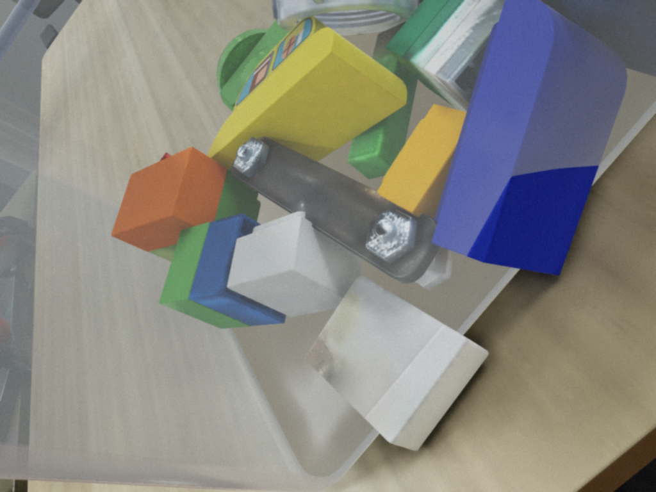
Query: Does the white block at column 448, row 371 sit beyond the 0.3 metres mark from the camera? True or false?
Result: false
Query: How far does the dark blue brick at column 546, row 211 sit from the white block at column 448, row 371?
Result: Taking depth into account, the white block at column 448, row 371 and the dark blue brick at column 546, row 211 are 0.048 metres apart.
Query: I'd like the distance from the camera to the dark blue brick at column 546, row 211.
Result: The z-distance from the camera to the dark blue brick at column 546, row 211 is 0.137 metres.
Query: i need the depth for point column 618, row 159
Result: Point column 618, row 159 is at a depth of 0.150 metres.
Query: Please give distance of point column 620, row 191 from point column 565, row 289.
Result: The straight-line distance between point column 620, row 191 and point column 565, row 289 is 0.030 metres.
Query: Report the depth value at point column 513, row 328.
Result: Point column 513, row 328 has a depth from the camera of 0.150 metres.
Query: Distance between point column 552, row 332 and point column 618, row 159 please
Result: Between point column 552, row 332 and point column 618, row 159, the distance is 0.052 metres.
